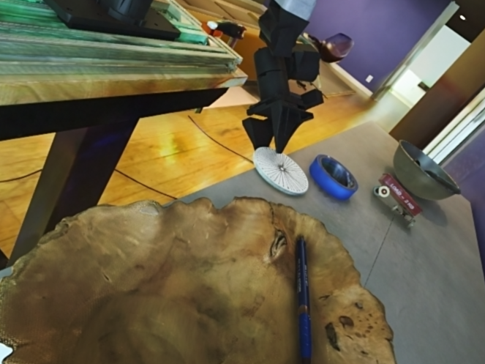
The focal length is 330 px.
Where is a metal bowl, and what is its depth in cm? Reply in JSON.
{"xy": [410, 179], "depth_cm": 80.9}
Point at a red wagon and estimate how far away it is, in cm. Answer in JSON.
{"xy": [385, 190], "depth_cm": 65.1}
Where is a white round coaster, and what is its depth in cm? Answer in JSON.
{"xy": [290, 176], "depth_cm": 52.8}
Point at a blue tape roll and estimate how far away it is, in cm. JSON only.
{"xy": [316, 172], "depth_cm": 58.1}
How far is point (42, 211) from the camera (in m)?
0.56
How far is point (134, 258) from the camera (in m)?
0.25
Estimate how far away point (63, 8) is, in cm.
38.6
